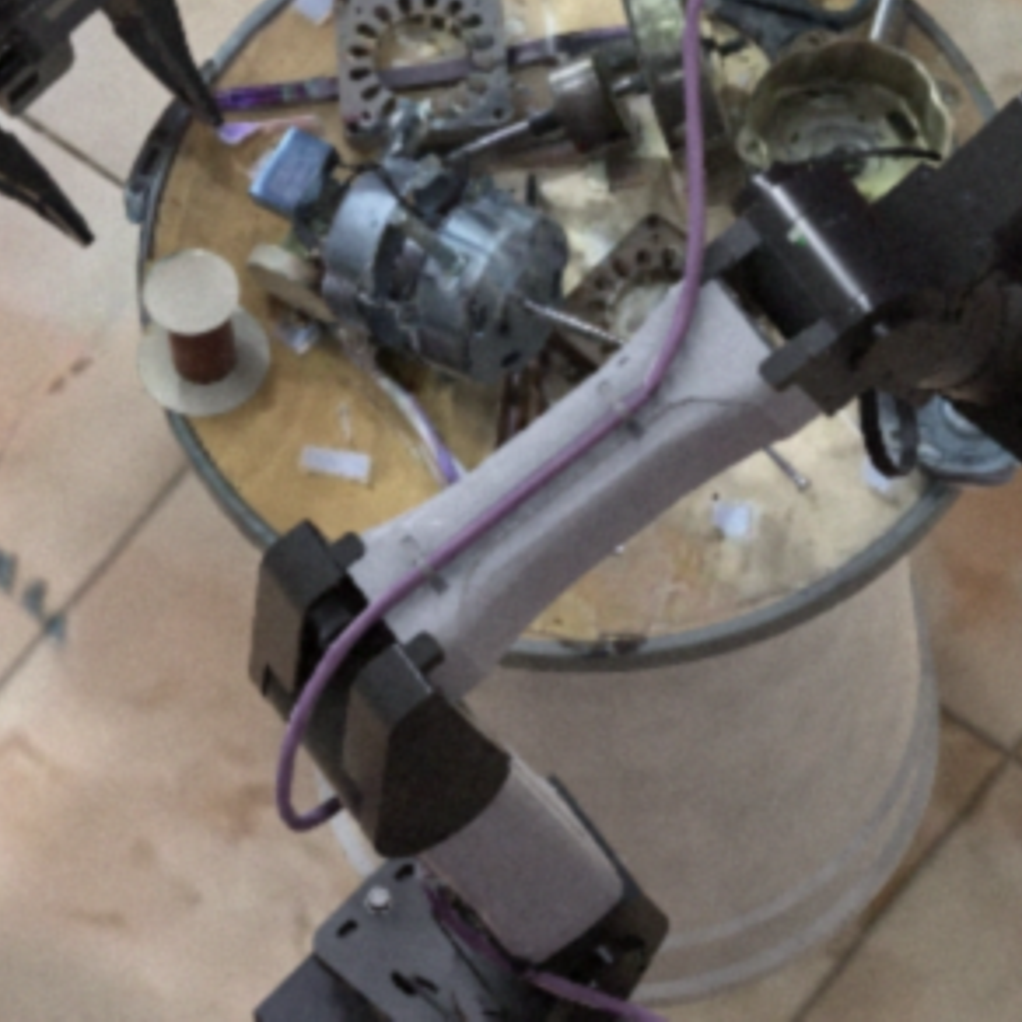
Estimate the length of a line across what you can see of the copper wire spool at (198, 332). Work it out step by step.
Real size ≈ 5.2 cm
Edges: (143, 332), (261, 332)
Size in pixels = 261 - 143 = 118 px
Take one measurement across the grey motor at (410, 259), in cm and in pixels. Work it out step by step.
Real size ≈ 14.4 cm
Edges: (280, 140), (525, 363)
Size in pixels = sqrt((525 - 280)^2 + (363 - 140)^2) = 331 px
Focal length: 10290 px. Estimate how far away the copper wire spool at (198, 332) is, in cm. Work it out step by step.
Distance = focal length * real size / size in pixels = 10290 * 5.2 / 118 = 453.5 cm
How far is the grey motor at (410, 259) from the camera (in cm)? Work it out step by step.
Distance = focal length * real size / size in pixels = 10290 * 14.4 / 331 = 447.7 cm
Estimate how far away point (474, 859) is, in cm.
408.7
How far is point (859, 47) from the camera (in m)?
4.503
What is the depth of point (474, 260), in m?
4.421
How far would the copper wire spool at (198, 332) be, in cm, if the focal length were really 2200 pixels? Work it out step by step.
Distance = focal length * real size / size in pixels = 2200 * 5.2 / 118 = 96.9 cm
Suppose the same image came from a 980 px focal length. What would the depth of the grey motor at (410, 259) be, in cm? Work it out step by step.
Distance = focal length * real size / size in pixels = 980 * 14.4 / 331 = 42.6 cm
